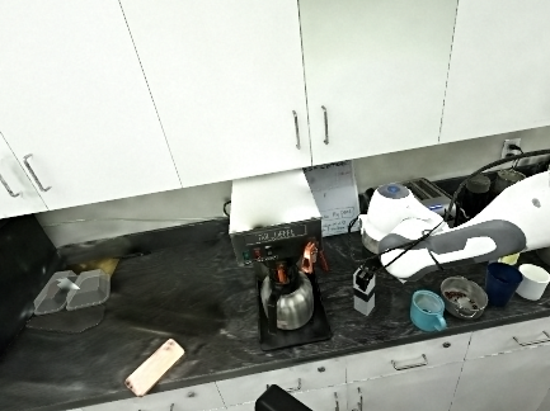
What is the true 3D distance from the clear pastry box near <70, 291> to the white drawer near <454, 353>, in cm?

About 138.0 cm apart.

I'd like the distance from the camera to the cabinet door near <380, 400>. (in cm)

Around 108.5 cm.

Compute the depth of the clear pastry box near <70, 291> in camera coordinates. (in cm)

114.4 cm or so.

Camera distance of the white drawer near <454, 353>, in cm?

96.9 cm or so.

